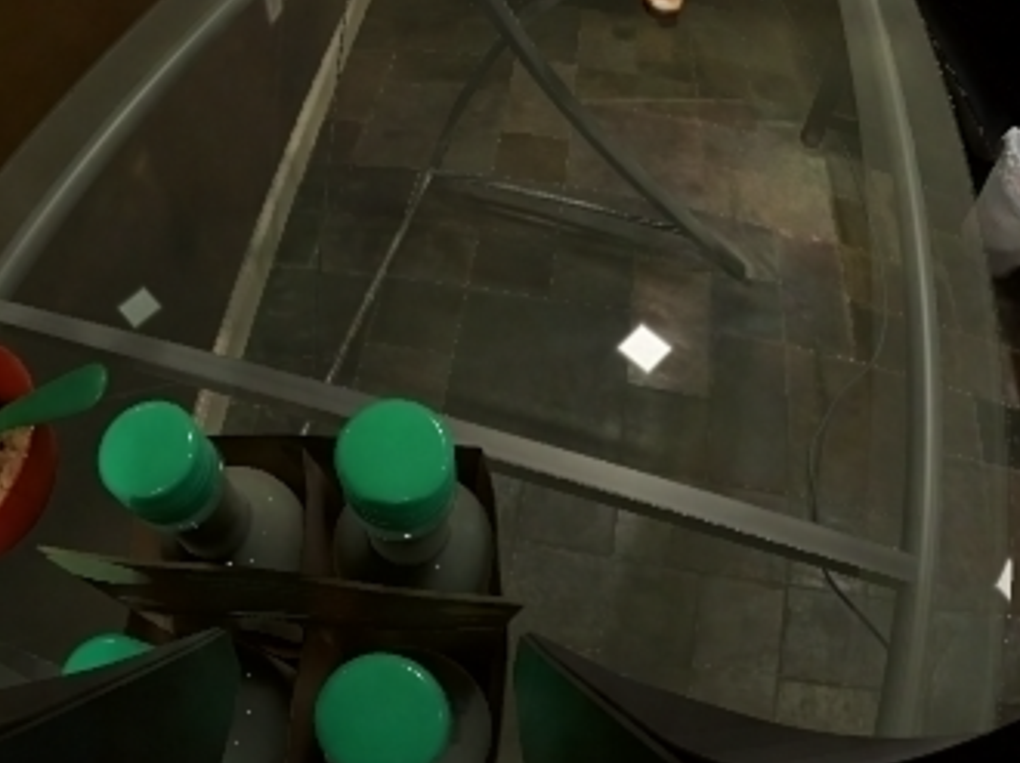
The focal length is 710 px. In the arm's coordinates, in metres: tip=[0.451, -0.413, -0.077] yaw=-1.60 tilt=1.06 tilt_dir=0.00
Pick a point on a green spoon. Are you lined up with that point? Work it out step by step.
Green spoon: at (29, 409)
Spot straight below the gripper: (383, 663)
Offset right in the image ≈ -0.181 m
Offset up in the image ≈ 0.123 m
Image right, in the arm's axes = (cos(yaw), sin(yaw)) = (cos(-1.60), sin(-1.60)) = (-0.029, -1.000)
Image up, in the arm's axes = (-sin(yaw), cos(yaw)) = (1.000, -0.029)
Move = offset right * image right + offset up * image up = -0.181 * (-0.029, -1.000) + 0.123 * (1.000, -0.029) = (0.128, 0.177) m
Target = tip + move = (0.451, -0.413) + (0.128, 0.177) = (0.579, -0.236) m
Length of the move = sqrt(0.128^2 + 0.177^2) = 0.218 m
Lined up (within 0.02 m)? 0.218 >= 0.02, so no
